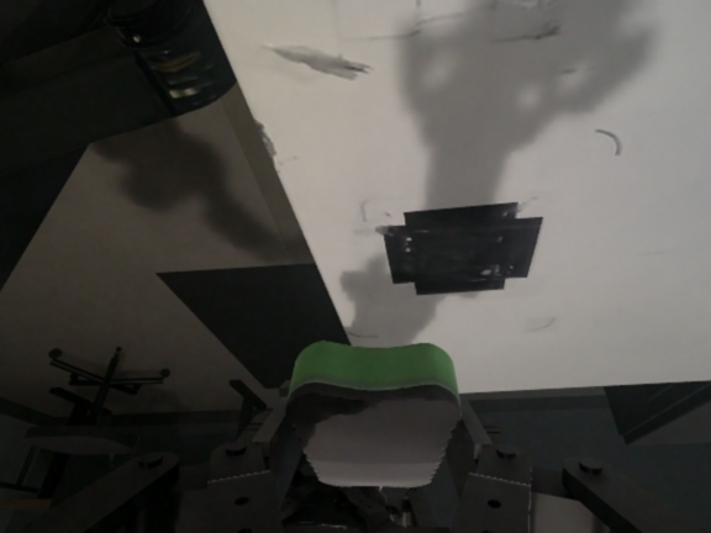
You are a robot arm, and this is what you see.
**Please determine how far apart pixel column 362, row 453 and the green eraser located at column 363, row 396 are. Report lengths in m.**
roughly 0.045 m

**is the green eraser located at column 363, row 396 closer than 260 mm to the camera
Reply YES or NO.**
YES

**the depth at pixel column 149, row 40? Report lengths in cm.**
roughly 47.0 cm

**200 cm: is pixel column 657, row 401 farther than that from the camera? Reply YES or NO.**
NO

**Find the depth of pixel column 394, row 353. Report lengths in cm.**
roughly 12.4 cm

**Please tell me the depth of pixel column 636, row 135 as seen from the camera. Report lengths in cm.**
roughly 30.4 cm

